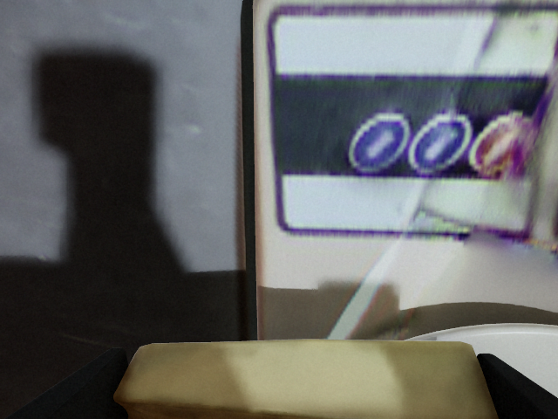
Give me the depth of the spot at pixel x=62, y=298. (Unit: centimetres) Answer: About 18 cm.
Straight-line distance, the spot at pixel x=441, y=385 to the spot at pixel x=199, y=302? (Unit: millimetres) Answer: About 99 mm.
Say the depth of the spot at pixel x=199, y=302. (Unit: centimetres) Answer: About 18 cm.
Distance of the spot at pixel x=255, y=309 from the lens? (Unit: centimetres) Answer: About 17 cm.
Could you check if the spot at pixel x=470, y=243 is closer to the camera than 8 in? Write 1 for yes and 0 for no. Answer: 1
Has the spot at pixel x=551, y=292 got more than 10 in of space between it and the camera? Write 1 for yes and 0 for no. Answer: 0
